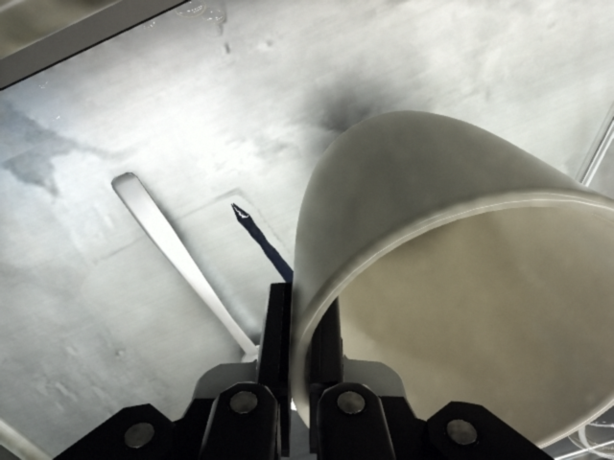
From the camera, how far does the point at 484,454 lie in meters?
0.08

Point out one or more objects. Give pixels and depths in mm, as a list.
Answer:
- spoon (152, 221): 208 mm

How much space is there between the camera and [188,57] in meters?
0.17

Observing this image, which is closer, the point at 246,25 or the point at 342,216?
the point at 342,216

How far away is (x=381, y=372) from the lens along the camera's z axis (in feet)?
0.32

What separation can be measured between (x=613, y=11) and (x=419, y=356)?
0.502 ft

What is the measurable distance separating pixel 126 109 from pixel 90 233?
6.3 cm

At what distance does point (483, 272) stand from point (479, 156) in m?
0.08

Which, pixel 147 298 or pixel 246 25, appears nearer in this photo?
pixel 246 25

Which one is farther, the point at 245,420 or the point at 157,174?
the point at 157,174

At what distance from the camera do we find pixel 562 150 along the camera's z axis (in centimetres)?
21.8

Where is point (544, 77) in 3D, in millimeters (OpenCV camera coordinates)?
(98, -63, 196)

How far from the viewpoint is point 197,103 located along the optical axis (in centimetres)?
18.6

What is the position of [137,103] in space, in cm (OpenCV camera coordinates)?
(-6.5, -4.9, 18.3)

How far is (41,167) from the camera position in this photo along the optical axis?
193mm

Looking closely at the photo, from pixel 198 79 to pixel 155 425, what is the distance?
0.14 m

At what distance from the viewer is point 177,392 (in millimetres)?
278

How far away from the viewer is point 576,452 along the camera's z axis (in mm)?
347
